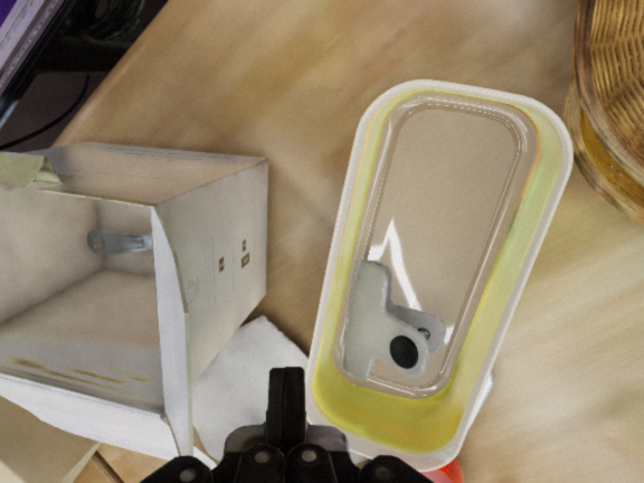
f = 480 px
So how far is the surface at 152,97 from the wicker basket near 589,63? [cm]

It's about 28 cm.

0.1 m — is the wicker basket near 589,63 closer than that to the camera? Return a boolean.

False

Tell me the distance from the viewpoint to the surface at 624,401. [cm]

The depth is 34 cm.

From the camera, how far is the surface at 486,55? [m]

The camera is 0.29 m from the surface at 486,55.

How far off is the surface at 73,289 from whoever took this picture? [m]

Maybe 0.37 m.

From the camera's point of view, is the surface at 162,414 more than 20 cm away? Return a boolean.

True

